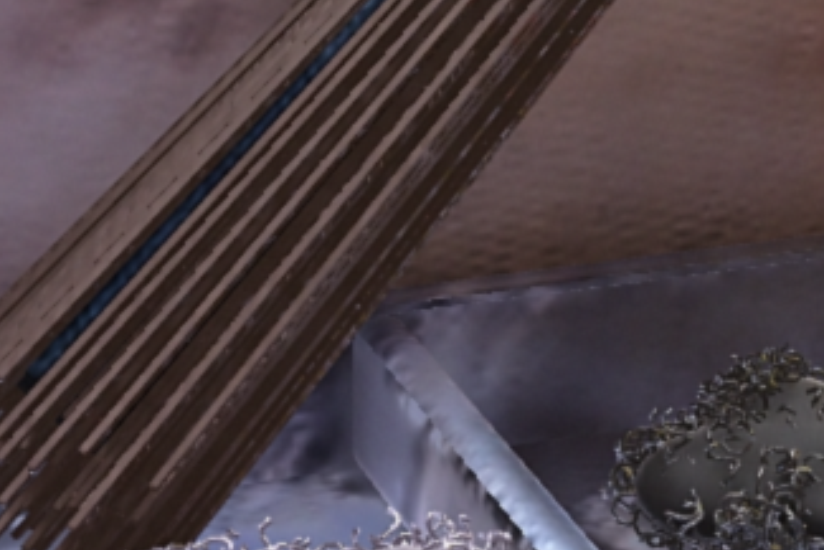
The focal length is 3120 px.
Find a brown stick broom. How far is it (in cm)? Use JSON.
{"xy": [224, 318], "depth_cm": 48.0}
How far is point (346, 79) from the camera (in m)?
0.493
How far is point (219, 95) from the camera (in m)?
0.503
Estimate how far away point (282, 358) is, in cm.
49.0
